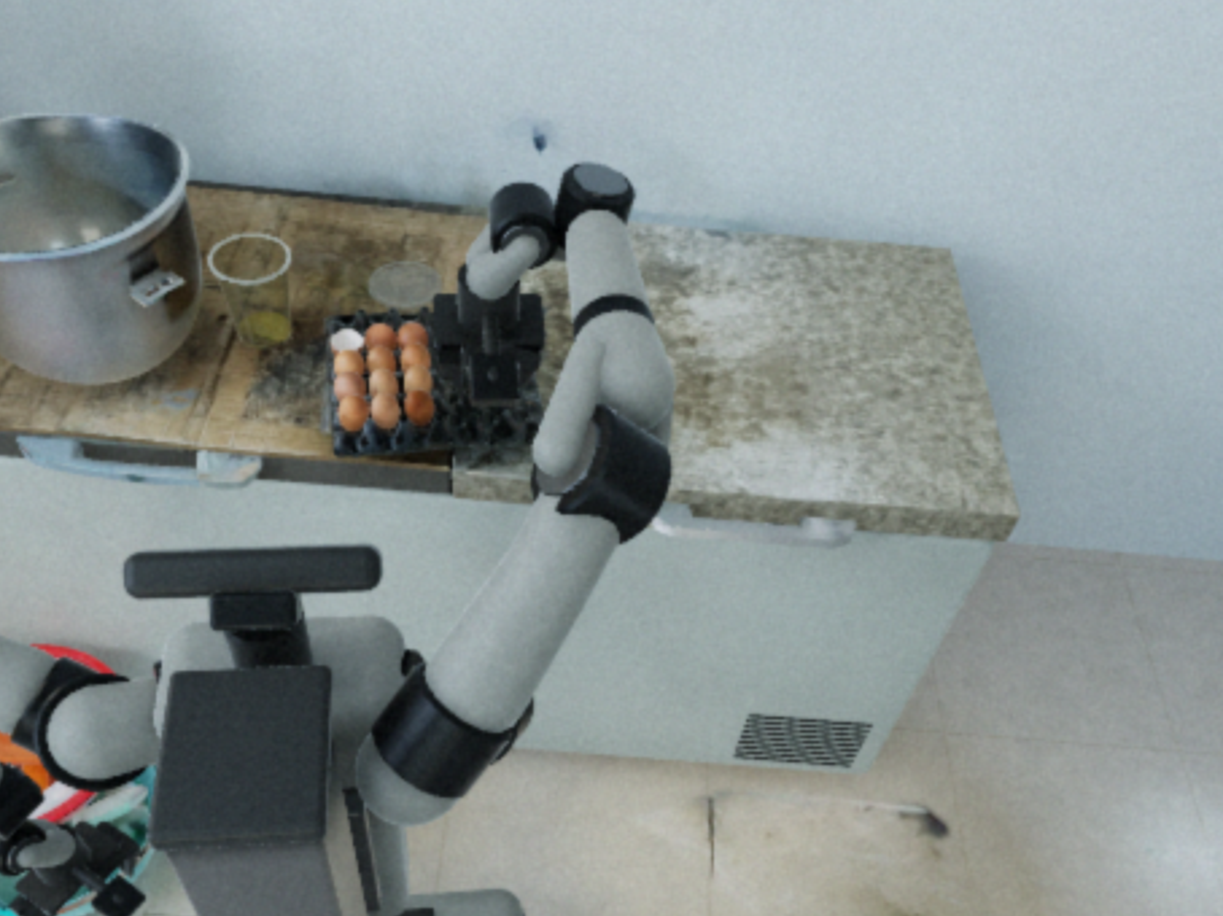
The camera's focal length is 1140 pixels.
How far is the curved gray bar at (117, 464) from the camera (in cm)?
152.6
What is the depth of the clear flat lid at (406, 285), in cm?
174.2
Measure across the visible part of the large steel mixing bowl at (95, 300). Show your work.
Real span ≈ 36.3 cm
Edge pixels: (35, 113), (69, 382)
Apparent span = sqrt((69 - 35)^2 + (382 - 113)^2) = 271 px
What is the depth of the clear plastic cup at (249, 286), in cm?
156.8
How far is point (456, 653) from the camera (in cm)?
80.3
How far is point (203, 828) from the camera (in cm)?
71.3
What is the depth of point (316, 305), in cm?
169.7
